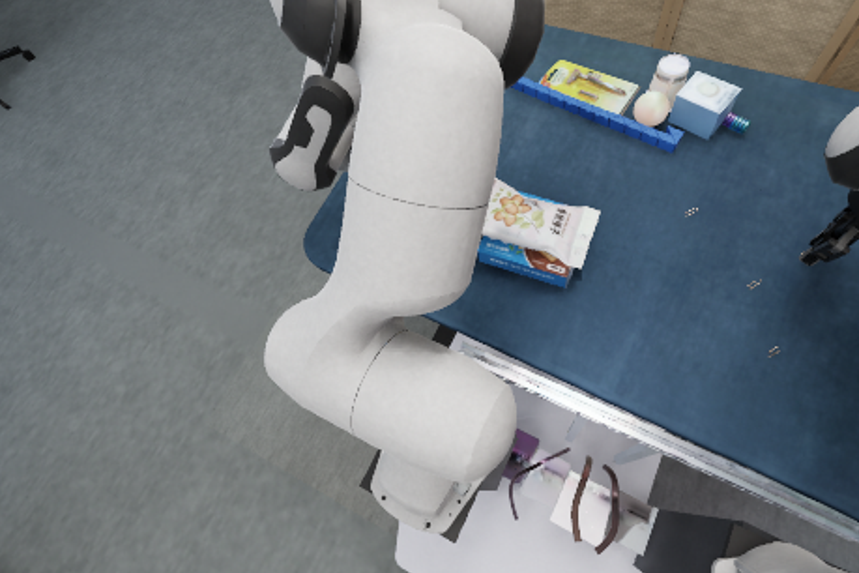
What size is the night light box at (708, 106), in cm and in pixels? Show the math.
True size ≈ 9.5 cm
Endpoints: (679, 92), (725, 115)
Apparent size = √((725 − 679)² + (115 − 92)²) = 51 px
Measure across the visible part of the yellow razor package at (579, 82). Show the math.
True size ≈ 19.5 cm
Endpoints: (546, 72), (632, 100)
Apparent size = √((632 − 546)² + (100 − 72)²) = 90 px
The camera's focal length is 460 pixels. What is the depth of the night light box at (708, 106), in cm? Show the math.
Distance from the camera = focal length × true size ÷ apparent size = 460 × 9.5 ÷ 51 = 85.7 cm
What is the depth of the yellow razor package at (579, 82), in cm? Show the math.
Distance from the camera = focal length × true size ÷ apparent size = 460 × 19.5 ÷ 90 = 99.7 cm
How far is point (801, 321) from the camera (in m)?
0.729
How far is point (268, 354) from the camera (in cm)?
43.4
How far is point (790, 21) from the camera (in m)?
1.269
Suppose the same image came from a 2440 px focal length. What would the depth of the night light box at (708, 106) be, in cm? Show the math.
Distance from the camera = focal length × true size ÷ apparent size = 2440 × 9.5 ÷ 51 = 454.5 cm
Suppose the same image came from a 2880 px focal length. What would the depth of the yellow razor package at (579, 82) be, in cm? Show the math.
Distance from the camera = focal length × true size ÷ apparent size = 2880 × 19.5 ÷ 90 = 624.0 cm
